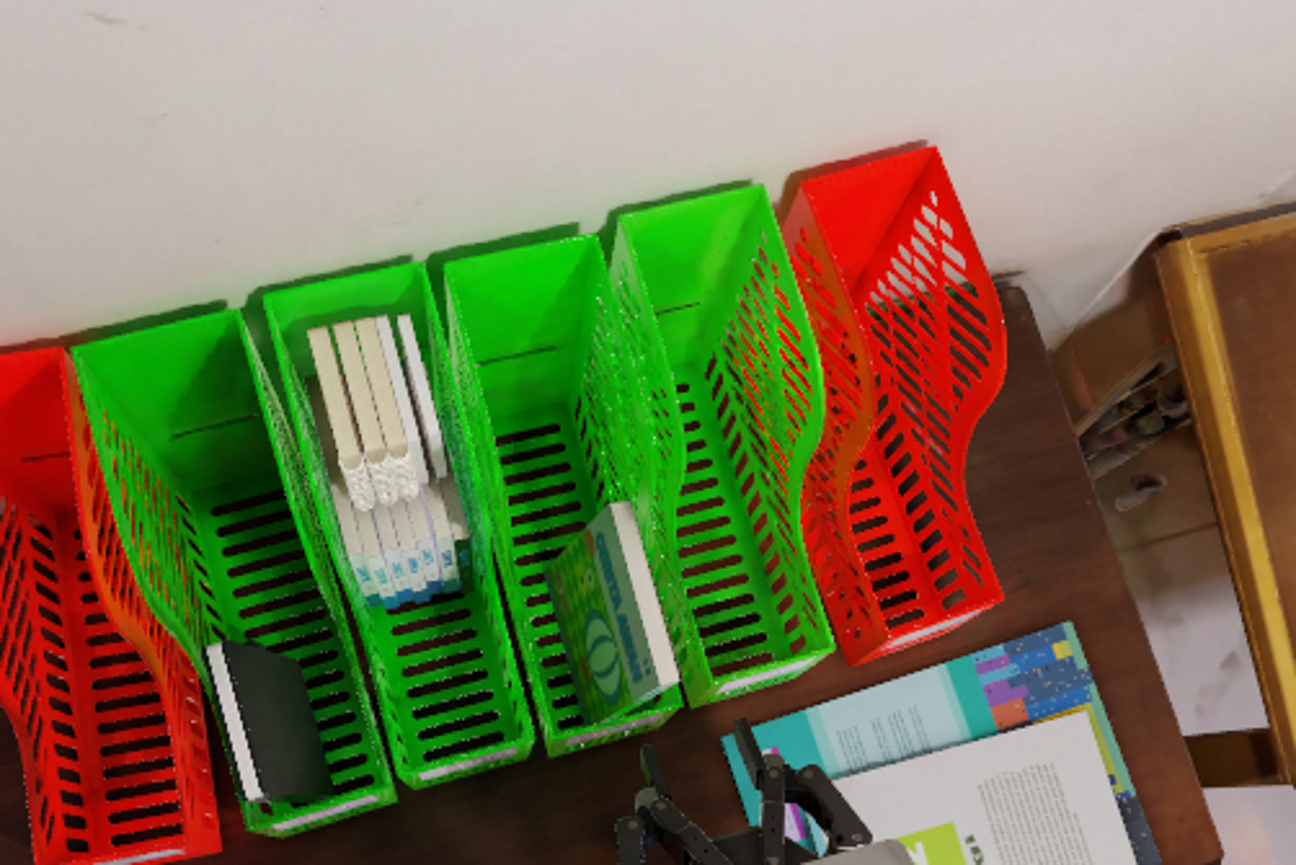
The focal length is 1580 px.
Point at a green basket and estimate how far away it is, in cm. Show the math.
Location: (179, 357)
Edge pixels: (161, 325), (305, 831)
Apparent size = sqrt((305 - 161)^2 + (831 - 325)^2) = 526 px
Actual size: about 30.2 cm
Distance = focal length * actual size / apparent size = 1580 * 30.2 / 526 = 90.7 cm
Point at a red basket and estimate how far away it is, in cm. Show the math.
Location: (845, 207)
Edge pixels: (884, 160), (918, 642)
Apparent size = sqrt((918 - 884)^2 + (642 - 160)^2) = 483 px
Actual size: about 29.7 cm
Distance = focal length * actual size / apparent size = 1580 * 29.7 / 483 = 97.2 cm
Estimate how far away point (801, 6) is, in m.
0.70
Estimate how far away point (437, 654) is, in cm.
106.5
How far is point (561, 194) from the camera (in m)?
0.82
